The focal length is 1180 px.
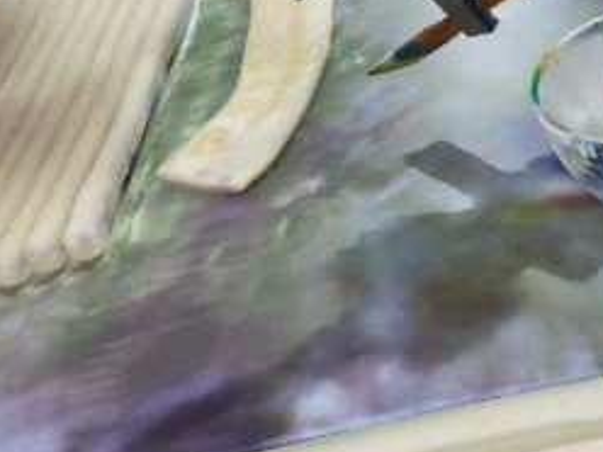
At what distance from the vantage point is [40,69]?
98.7 centimetres

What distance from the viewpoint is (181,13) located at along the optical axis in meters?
1.007

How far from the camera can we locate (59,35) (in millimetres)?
1040

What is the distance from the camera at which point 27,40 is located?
1.055 meters

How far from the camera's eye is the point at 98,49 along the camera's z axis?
3.235 ft

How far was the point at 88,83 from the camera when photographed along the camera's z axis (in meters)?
0.936

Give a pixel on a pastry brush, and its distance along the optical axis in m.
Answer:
(421, 40), 0.635 m

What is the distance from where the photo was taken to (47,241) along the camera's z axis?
752 millimetres

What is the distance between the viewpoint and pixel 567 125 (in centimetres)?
65.0
